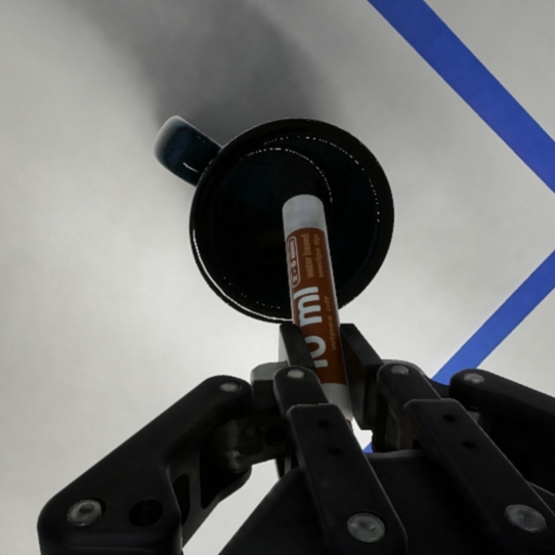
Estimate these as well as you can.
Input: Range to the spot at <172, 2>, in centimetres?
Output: 27.9
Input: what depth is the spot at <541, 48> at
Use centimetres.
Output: 31.4
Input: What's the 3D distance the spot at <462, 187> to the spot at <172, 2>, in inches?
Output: 8.9
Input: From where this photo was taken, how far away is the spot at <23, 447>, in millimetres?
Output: 345
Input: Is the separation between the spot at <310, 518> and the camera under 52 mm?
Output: no
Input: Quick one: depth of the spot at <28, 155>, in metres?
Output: 0.291
